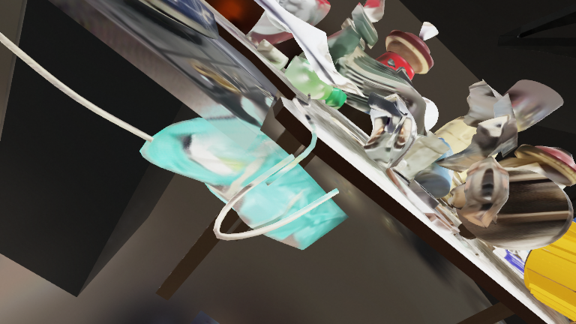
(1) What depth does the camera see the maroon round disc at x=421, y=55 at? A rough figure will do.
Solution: It's roughly 65cm from the lens.
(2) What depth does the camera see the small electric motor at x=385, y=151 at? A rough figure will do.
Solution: It's roughly 30cm from the lens.
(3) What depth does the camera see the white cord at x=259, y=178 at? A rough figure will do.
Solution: It's roughly 21cm from the lens.
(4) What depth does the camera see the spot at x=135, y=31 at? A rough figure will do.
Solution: It's roughly 20cm from the lens.
